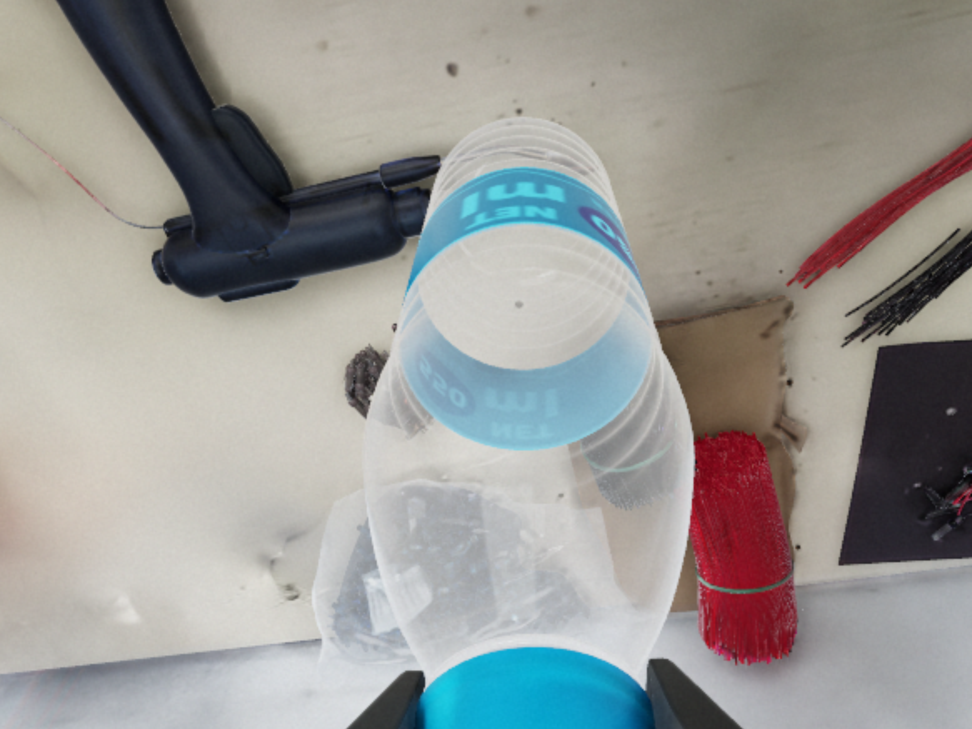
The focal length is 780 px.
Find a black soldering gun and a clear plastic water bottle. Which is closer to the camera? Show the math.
Black soldering gun: pixel (225, 184), depth: about 31.7 cm
Clear plastic water bottle: pixel (536, 469), depth: about 11.4 cm
Comparison: 11.4 < 31.7
Closer: clear plastic water bottle
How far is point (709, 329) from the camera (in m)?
0.358
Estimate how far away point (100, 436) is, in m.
0.424
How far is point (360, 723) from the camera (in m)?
0.091
